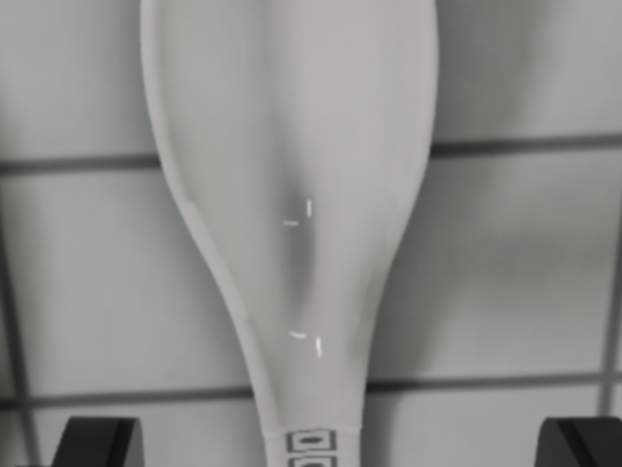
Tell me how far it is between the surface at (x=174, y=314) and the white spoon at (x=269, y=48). around 4.5 cm
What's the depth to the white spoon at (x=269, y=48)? around 13.6 cm
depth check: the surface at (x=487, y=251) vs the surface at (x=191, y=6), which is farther the surface at (x=487, y=251)
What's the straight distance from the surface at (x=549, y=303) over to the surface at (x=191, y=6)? around 7.4 cm
